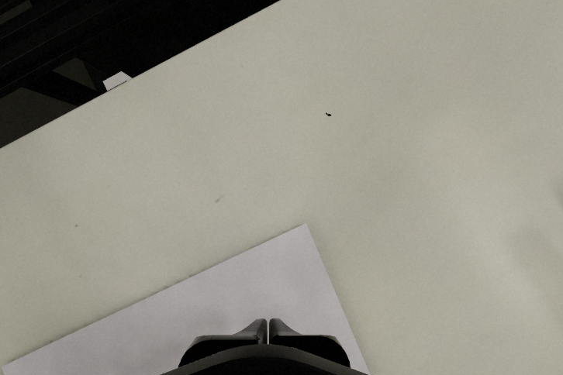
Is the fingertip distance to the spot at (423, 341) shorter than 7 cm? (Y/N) N
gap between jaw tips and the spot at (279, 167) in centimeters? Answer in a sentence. The spot at (279, 167) is 9.5 cm away.
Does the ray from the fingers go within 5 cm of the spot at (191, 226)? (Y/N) N
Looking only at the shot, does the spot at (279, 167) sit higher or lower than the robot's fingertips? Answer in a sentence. The spot at (279, 167) is higher in the shot.
